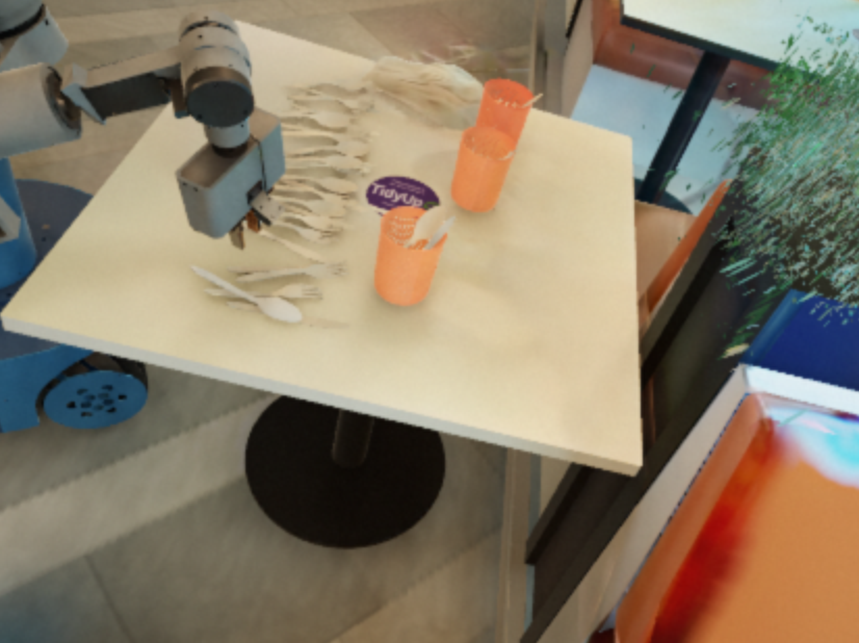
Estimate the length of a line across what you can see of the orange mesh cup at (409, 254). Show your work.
Physical size ≈ 13.6 cm
Opposite edges: (403, 305), (416, 208)
Size in the image = √((416 - 403)² + (305 - 208)²) = 98 px
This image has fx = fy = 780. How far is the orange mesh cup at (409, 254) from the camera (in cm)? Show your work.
Depth = focal length · physical size / size in the image = 780 · 13.6 / 98 = 108.2 cm
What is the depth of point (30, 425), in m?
1.54
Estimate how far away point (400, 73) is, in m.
1.43
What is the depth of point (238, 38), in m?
0.73
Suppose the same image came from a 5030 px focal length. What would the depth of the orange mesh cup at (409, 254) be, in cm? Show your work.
Depth = focal length · physical size / size in the image = 5030 · 13.6 / 98 = 698.0 cm
